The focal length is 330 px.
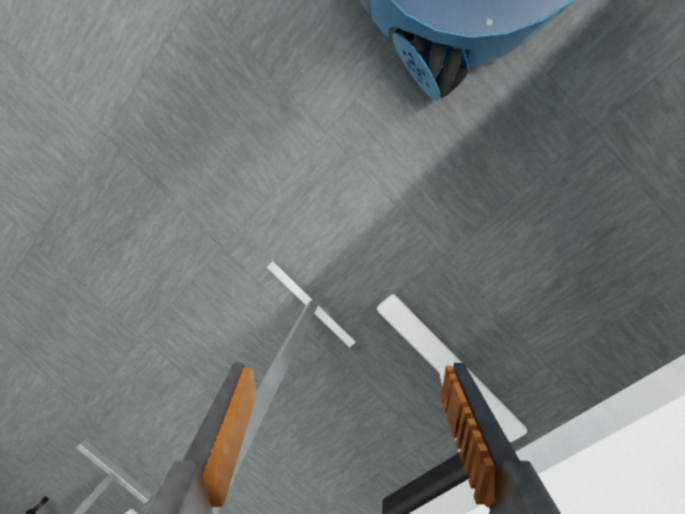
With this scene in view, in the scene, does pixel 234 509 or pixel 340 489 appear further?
pixel 234 509

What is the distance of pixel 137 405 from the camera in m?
1.335

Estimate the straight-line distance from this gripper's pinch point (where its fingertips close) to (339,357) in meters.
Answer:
1.075

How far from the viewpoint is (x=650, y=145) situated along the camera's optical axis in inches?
33.89

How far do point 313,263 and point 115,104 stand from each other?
2.540ft

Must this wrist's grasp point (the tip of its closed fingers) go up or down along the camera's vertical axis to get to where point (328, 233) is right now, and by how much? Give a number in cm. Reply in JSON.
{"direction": "up", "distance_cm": 11.7}

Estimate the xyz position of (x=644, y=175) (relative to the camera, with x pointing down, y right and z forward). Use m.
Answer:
(-0.217, 0.801, 0.881)

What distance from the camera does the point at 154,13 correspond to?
929mm

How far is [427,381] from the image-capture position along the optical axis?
113.4 cm

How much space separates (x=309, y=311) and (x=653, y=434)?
2.787ft

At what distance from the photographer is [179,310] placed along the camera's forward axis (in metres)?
1.186

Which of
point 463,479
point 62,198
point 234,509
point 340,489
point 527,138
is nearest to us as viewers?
point 463,479

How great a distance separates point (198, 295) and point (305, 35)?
87.2cm

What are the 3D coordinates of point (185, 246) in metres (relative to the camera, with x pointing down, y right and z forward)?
(-0.034, -0.525, 1.114)

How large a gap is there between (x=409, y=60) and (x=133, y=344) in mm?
1324

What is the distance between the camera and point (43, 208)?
1.145 meters

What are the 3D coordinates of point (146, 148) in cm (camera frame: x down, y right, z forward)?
(-33.9, -61.4, 103.9)

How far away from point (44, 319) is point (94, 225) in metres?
0.479

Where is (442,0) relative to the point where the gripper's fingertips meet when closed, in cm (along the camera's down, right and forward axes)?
(-51.9, 18.3, 49.3)

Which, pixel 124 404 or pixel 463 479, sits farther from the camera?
pixel 124 404

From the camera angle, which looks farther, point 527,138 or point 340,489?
point 340,489

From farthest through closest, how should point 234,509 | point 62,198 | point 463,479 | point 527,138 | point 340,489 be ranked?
1. point 234,509
2. point 340,489
3. point 62,198
4. point 527,138
5. point 463,479

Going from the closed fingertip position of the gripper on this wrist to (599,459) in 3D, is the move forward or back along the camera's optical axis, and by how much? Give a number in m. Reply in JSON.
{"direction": "forward", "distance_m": 0.108}

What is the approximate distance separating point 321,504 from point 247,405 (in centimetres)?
156.7

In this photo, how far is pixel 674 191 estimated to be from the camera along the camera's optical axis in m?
0.882

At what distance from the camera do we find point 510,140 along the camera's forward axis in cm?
90.0

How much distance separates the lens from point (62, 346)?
4.271 feet
